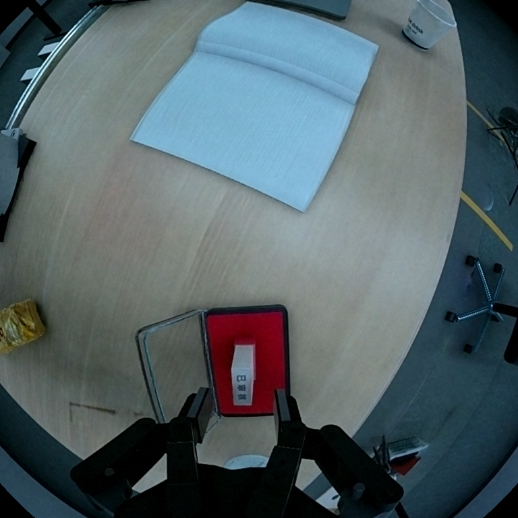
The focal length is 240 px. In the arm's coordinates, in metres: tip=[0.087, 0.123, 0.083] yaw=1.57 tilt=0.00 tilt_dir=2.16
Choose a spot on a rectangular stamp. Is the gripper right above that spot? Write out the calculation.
Rectangular stamp: pixel (240, 388)
Where the gripper would land: (243, 392)
Offset right in the picture ≈ -0.001 m
Offset up in the picture ≈ 0.003 m
Picture right, in the arm's axes = (cos(yaw), sin(yaw)) = (cos(1.57), sin(1.57)) = (0.001, 1.000)
Picture up, in the arm's axes = (-sin(yaw), cos(yaw)) = (-1.000, 0.001)
Move = offset right · picture right + offset up · picture up = -0.001 · (0.001, 1.000) + 0.003 · (-1.000, 0.001) = (-0.003, -0.001) m
Target = tip + move = (0.087, 0.123) + (-0.003, -0.001) = (0.084, 0.122) m
Distance to move = √((-0.003)² + (-0.001)²) = 0.003 m
Lined up (within 0.02 m)? 0.003 < 0.02, so yes
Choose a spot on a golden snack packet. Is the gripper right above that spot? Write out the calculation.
Golden snack packet: pixel (24, 325)
Where the gripper would land: (243, 392)
Offset right in the picture ≈ -0.288 m
Offset up in the picture ≈ 0.011 m
Picture right, in the arm's axes = (cos(yaw), sin(yaw)) = (cos(1.57), sin(1.57)) = (0.001, 1.000)
Picture up, in the arm's axes = (-sin(yaw), cos(yaw)) = (-1.000, 0.001)
Move = offset right · picture right + offset up · picture up = -0.288 · (0.001, 1.000) + 0.011 · (-1.000, 0.001) = (-0.011, -0.288) m
Target = tip + move = (0.087, 0.123) + (-0.011, -0.288) = (0.076, -0.165) m
Distance to move = √((-0.011)² + (-0.288)²) = 0.288 m
Lined up (within 0.02 m)? 0.288 ≥ 0.02, so no
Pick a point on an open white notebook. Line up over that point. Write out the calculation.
Open white notebook: pixel (280, 79)
Where the gripper would land: (243, 392)
Offset right in the picture ≈ 0.036 m
Offset up in the picture ≈ 0.300 m
Picture right, in the arm's axes = (cos(yaw), sin(yaw)) = (cos(1.57), sin(1.57)) = (0.001, 1.000)
Picture up, in the arm's axes = (-sin(yaw), cos(yaw)) = (-1.000, 0.001)
Move = offset right · picture right + offset up · picture up = 0.036 · (0.001, 1.000) + 0.300 · (-1.000, 0.001) = (-0.300, 0.036) m
Target = tip + move = (0.087, 0.123) + (-0.300, 0.036) = (-0.213, 0.159) m
Distance to move = √((-0.300)² + 0.036²) = 0.302 m
Lined up already (within 0.02 m)? 0.302 ≥ 0.02, so no
